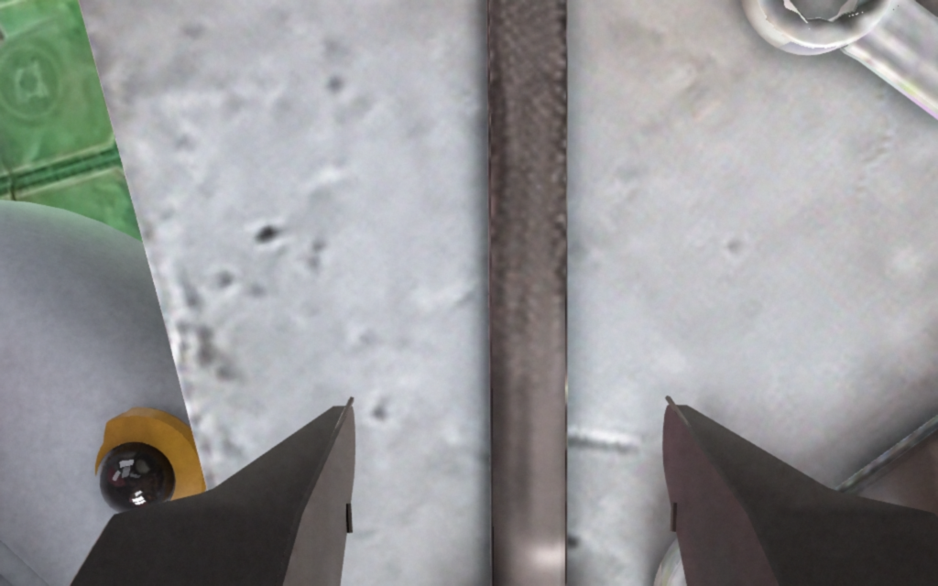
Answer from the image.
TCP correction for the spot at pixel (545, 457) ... 7 mm right, 23 mm down
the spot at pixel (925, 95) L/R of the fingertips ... right
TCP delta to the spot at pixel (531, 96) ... 5 mm right, 24 mm up, 45 mm forward
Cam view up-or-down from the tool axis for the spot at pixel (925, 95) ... up
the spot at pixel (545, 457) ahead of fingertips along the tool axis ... 35 mm
